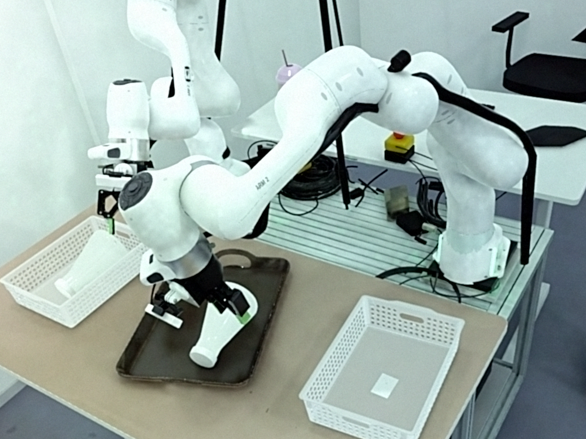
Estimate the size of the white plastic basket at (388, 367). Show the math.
True span ≈ 21.5 cm
Edge pixels: (330, 345), (438, 392)
Span in the image = √((438 - 330)² + (392 - 345)²) = 118 px
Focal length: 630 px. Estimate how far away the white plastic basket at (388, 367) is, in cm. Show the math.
Distance = focal length · true span / span in the image = 630 · 21.5 / 118 = 114.8 cm
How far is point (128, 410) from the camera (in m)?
1.204
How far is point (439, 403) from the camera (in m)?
1.150
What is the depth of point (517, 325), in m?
2.527
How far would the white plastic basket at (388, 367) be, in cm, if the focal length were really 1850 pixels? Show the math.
Distance = focal length · true span / span in the image = 1850 · 21.5 / 118 = 337.1 cm
